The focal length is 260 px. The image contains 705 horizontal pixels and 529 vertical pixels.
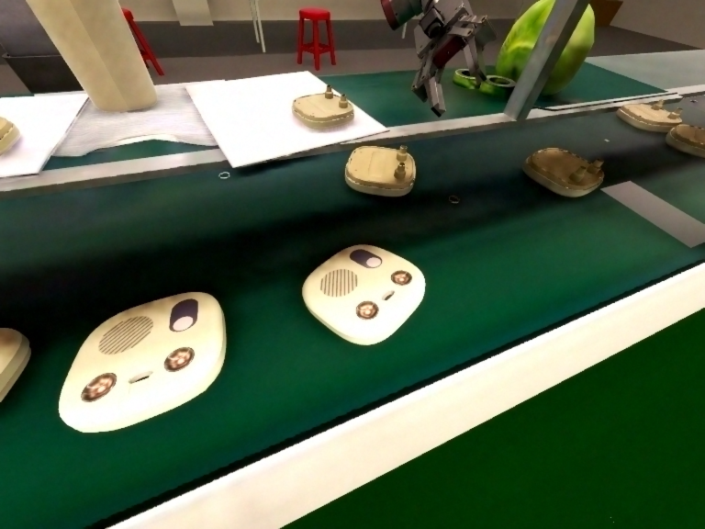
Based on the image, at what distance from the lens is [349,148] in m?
0.47

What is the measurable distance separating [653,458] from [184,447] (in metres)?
0.35

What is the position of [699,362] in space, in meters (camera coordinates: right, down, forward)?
(0.331, 0.093, 0.252)

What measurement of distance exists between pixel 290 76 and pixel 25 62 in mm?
525

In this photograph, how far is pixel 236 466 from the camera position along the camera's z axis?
0.19 meters

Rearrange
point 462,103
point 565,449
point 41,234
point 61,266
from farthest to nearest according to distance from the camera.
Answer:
point 462,103 > point 41,234 > point 61,266 > point 565,449

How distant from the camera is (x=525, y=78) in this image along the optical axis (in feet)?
1.72

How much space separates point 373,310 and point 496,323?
0.464ft

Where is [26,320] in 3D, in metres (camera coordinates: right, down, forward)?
(-0.306, 0.053, 0.247)

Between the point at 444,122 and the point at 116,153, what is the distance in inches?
22.81

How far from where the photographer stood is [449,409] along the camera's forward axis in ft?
0.70

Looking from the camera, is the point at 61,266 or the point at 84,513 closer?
the point at 84,513

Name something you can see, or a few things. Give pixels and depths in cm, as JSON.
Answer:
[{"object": "cream rounded-square casing", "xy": [391, 285], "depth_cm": 24.4}, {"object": "cream faceted column", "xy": [76, 37], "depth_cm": 39.6}, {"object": "grey white cloth", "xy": [178, 124], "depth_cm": 46.7}]

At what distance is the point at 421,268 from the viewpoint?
0.31m

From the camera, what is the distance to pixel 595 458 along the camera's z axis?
199 mm

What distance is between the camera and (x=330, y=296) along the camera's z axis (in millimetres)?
243

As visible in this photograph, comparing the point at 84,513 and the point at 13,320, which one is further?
the point at 13,320

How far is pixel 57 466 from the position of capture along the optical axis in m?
0.18
